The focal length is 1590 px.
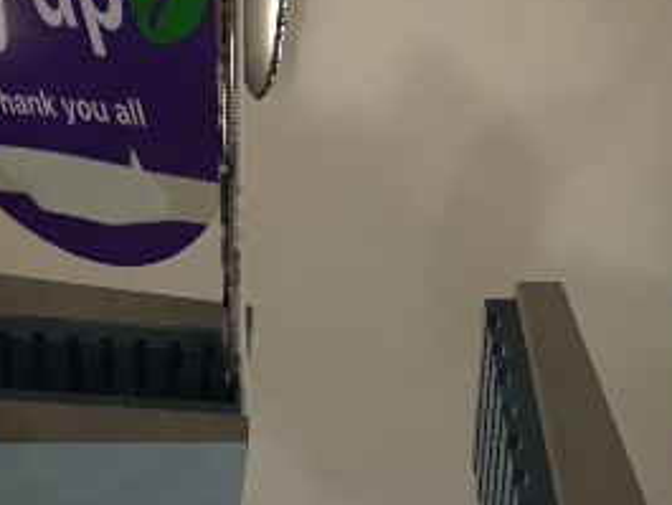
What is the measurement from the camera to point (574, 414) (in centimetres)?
12.9

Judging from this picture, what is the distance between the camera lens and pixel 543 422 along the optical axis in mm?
128

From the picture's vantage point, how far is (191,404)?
0.619 ft

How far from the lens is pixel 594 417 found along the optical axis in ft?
0.421

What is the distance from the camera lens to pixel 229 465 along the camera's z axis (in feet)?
0.617

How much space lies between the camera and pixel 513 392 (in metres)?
0.132
